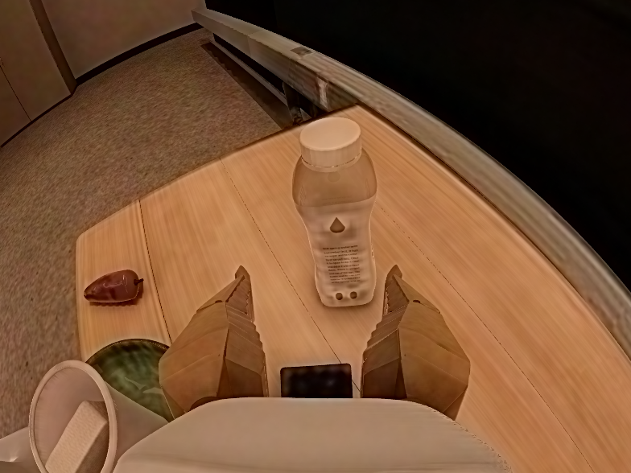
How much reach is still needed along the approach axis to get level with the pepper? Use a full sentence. Only counting the approach direction, the pepper is forward of the fingertip plane by 5.4 in.
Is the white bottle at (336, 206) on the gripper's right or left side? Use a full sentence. Relative to the gripper, the white bottle at (336, 206) is on the right.
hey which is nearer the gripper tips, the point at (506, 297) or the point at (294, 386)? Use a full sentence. Out of the point at (506, 297) and the point at (294, 386), the TCP is closer to the point at (294, 386).
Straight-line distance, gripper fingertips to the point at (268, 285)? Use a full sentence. The distance from the fingertips to the point at (268, 285) is 7.5 in.
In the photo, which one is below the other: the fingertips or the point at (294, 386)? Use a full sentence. The point at (294, 386) appears below the fingertips in the photo.
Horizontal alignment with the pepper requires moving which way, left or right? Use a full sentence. The lateral correction needed for the pepper is to the left.
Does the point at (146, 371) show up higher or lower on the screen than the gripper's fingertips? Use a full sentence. The point at (146, 371) is lower in the photo.
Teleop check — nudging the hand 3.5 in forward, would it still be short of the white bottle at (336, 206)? No
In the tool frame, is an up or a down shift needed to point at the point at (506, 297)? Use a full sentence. In the tool frame, the vertical direction toward the point at (506, 297) is down.
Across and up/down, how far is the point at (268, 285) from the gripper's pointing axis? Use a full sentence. In the end effector's frame, pointing the fingers straight at the point at (268, 285) calls for a shift of 2.4 in to the left and 3.1 in down.
